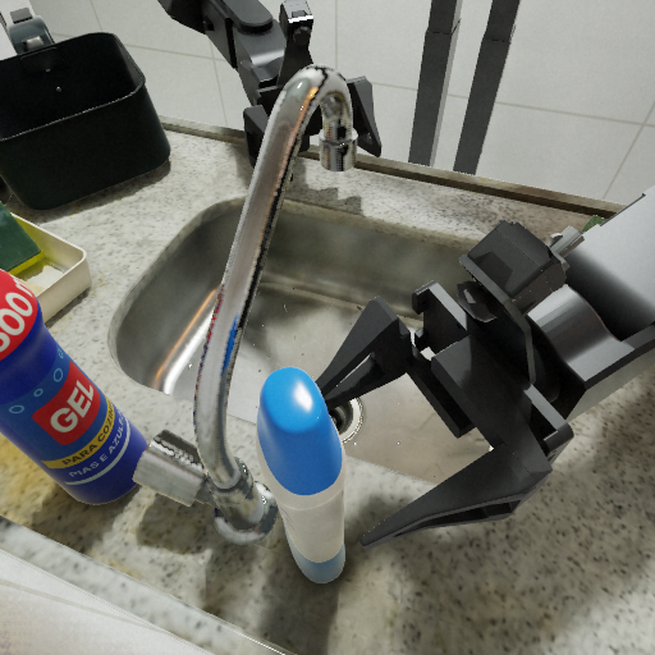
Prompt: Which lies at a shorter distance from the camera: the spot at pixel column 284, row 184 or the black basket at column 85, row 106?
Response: spot at pixel column 284, row 184

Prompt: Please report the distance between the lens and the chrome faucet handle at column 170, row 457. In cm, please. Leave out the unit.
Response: 30.9

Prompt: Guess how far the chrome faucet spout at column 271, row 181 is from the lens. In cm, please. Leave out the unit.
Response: 20.8

